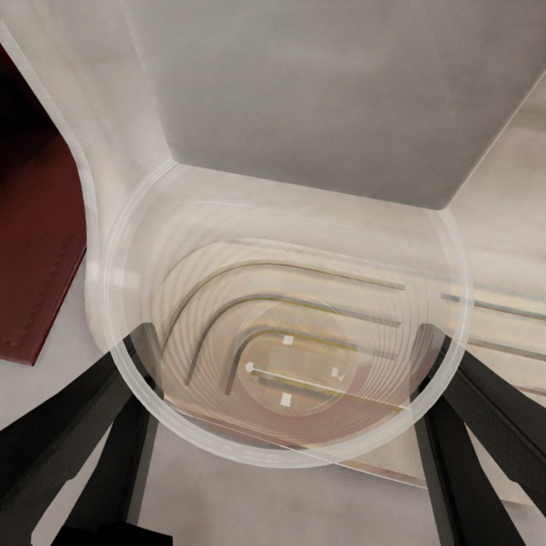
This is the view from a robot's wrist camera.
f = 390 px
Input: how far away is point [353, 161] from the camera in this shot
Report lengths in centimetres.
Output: 5.3 cm
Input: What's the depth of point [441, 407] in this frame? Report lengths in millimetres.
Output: 101 mm
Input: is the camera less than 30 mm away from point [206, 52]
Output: No
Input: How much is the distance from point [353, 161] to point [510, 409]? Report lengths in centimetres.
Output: 5.6 cm
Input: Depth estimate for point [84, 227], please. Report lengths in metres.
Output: 0.204 m
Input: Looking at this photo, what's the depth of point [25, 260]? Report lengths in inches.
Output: 7.7 in
